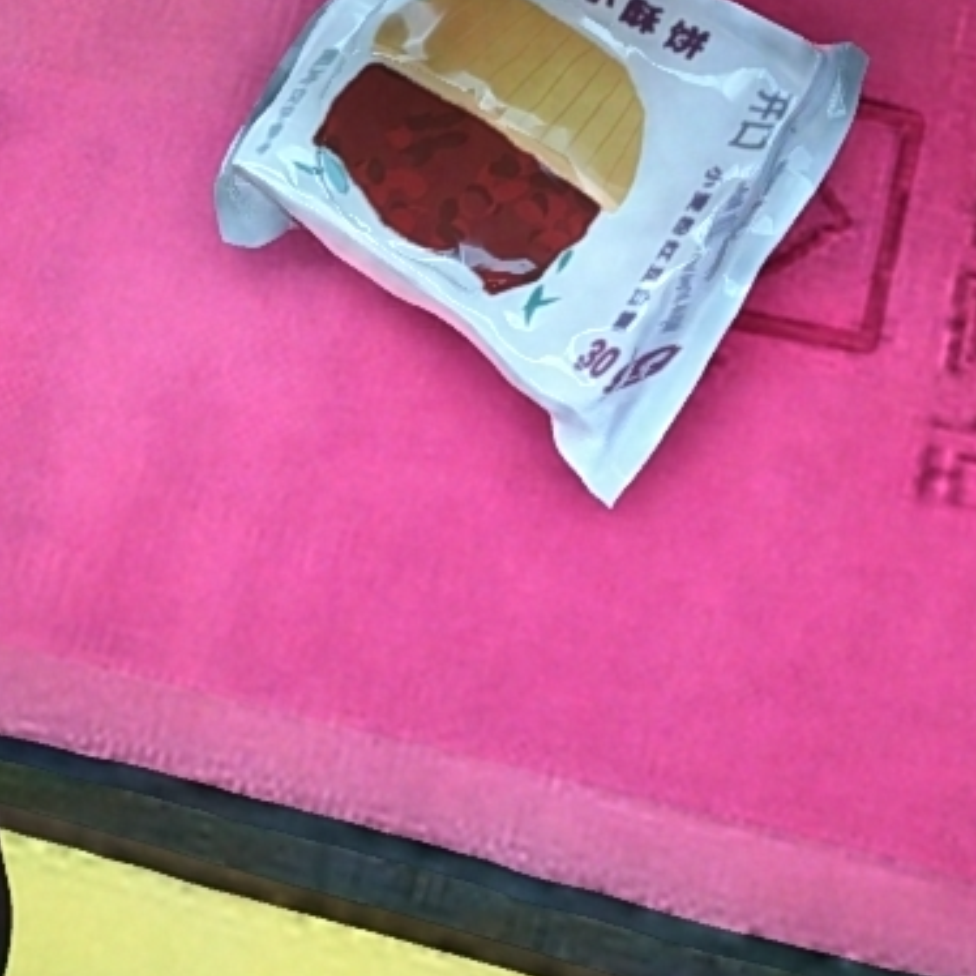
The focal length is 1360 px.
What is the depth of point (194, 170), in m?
0.28
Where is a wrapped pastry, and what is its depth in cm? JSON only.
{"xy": [598, 233], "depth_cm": 25.1}
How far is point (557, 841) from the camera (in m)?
0.26
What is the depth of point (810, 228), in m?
0.28
